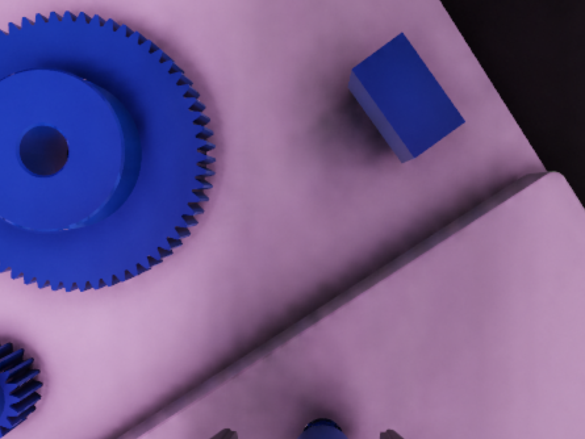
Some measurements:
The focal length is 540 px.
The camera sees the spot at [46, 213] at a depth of 4.5 inches.
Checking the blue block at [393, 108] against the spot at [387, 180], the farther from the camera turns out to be the spot at [387, 180].
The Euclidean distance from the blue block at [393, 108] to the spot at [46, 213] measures 2.9 inches.
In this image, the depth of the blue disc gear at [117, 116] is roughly 4.4 inches.
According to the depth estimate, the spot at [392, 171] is 5.1 inches from the camera.
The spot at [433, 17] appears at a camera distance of 5.0 inches.
